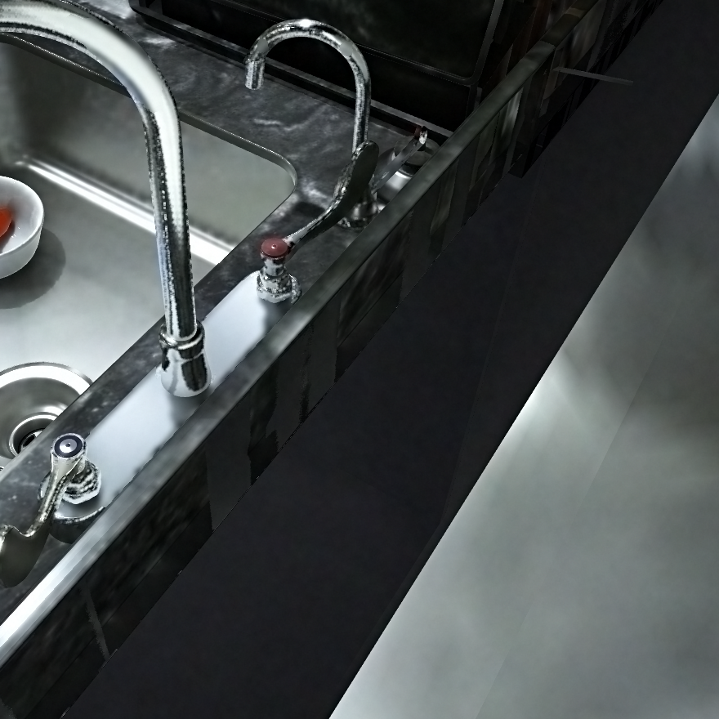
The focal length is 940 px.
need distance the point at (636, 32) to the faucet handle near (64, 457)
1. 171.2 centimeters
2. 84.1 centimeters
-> 2. 84.1 centimeters
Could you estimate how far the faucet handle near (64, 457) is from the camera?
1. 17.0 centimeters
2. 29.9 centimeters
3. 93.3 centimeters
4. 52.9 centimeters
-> 4. 52.9 centimeters
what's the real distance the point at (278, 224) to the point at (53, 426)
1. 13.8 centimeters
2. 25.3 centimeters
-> 2. 25.3 centimeters
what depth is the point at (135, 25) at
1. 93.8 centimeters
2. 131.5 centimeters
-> 1. 93.8 centimeters
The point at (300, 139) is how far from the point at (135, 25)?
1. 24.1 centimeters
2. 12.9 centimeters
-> 1. 24.1 centimeters
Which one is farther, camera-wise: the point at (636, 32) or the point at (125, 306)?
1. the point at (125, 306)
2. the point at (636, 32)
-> 2. the point at (636, 32)
